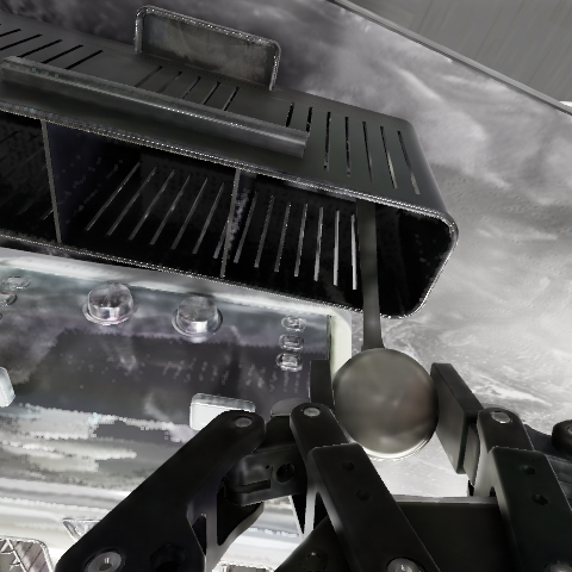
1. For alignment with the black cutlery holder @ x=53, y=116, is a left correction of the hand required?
Yes
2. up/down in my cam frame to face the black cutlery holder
Up
